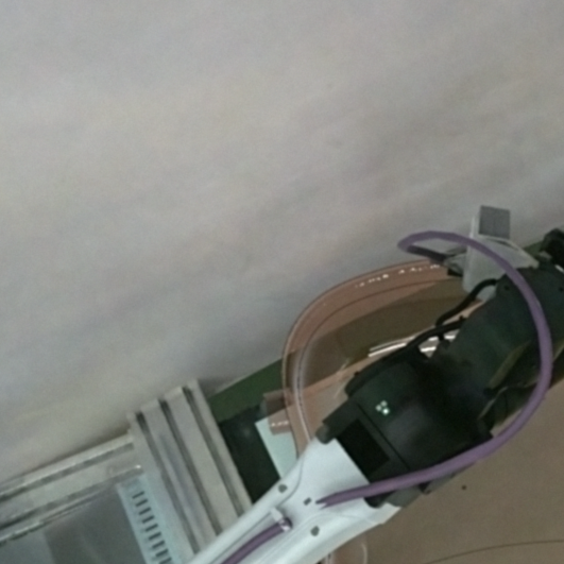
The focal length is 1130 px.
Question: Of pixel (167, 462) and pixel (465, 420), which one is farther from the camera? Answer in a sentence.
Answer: In this photo, of pixel (465, 420) and pixel (167, 462), the more distant one is pixel (167, 462).

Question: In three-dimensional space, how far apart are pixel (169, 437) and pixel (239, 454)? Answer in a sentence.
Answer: The Euclidean distance from pixel (169, 437) to pixel (239, 454) measures 0.3 ft.

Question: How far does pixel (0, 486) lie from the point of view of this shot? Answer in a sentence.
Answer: By my estimate, pixel (0, 486) is 4.2 ft from the camera.

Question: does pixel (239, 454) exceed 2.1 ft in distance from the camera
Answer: yes

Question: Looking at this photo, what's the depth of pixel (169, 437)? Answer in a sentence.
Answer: Pixel (169, 437) is at a depth of 4.2 ft.

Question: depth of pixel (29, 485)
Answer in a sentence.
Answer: The camera is separated from pixel (29, 485) by 4.2 ft.

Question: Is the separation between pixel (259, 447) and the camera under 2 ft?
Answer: no

